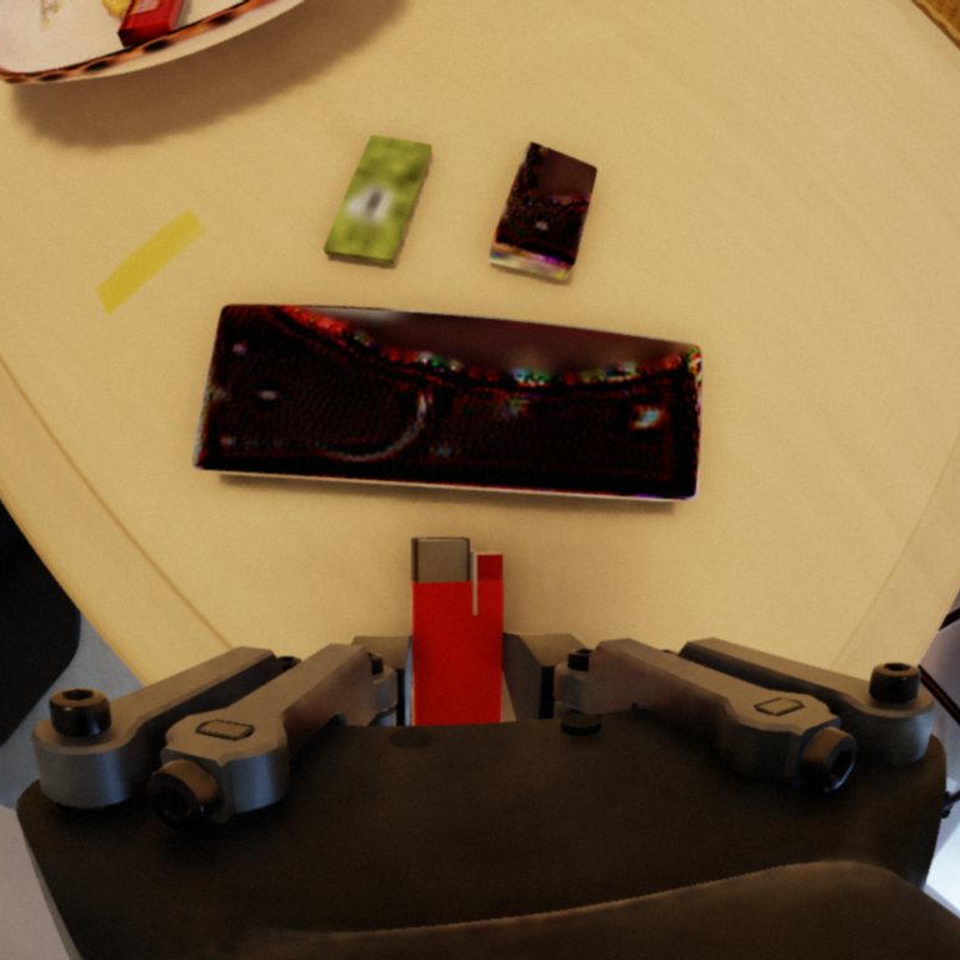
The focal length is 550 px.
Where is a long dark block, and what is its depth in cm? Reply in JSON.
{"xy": [304, 395], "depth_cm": 15.4}
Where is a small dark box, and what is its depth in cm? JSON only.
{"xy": [553, 194], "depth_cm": 16.5}
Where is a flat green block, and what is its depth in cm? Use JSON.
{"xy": [395, 160], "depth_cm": 17.4}
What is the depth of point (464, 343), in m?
0.154
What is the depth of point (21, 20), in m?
0.158
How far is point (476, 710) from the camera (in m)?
0.141
